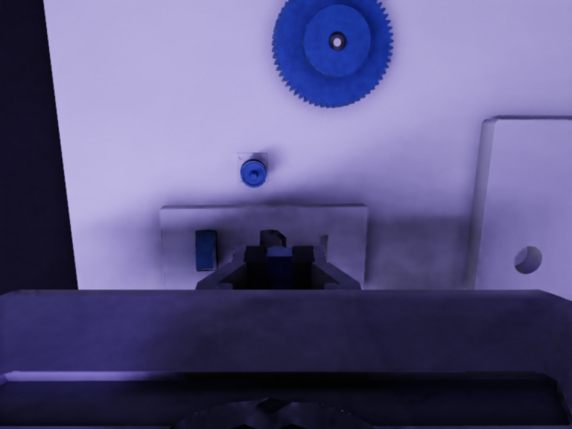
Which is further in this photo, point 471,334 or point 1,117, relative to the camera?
point 1,117

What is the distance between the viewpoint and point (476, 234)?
23.8 centimetres

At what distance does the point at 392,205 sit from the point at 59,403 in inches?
7.46

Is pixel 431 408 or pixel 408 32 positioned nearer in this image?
pixel 431 408

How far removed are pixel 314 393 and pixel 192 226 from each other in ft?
0.457

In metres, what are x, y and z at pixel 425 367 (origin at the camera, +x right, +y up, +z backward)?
(0.037, -0.040, -0.107)

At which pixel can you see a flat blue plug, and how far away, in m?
(202,249), 0.211 m

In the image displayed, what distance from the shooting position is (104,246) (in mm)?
230

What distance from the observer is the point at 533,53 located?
225mm

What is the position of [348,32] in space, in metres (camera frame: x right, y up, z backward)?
(0.030, 0.087, -0.195)

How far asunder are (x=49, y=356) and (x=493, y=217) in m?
0.222

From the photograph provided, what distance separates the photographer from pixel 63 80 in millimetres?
209

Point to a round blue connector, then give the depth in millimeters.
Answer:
(255, 176), 194 millimeters

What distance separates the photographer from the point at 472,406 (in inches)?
3.92

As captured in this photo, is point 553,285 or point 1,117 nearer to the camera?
point 1,117

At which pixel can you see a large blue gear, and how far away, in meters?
[307,18], 0.202 meters

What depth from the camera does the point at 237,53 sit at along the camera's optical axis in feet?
0.696

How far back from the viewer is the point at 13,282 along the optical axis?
0.238m

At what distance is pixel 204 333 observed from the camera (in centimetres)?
11.9

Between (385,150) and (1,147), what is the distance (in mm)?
211
